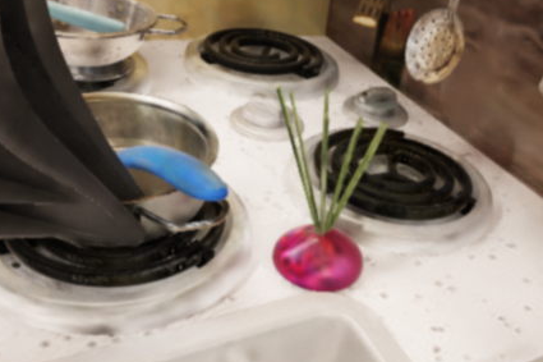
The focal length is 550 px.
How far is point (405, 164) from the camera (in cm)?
36.6
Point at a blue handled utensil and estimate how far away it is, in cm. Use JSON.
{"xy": [148, 157], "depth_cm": 24.2}
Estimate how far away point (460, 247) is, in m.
0.322
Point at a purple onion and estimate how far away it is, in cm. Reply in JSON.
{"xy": [309, 261], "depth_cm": 27.0}
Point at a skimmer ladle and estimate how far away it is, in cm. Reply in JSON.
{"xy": [446, 13], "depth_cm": 35.5}
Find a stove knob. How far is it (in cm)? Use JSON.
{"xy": [383, 102], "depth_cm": 44.2}
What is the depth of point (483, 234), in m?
0.337
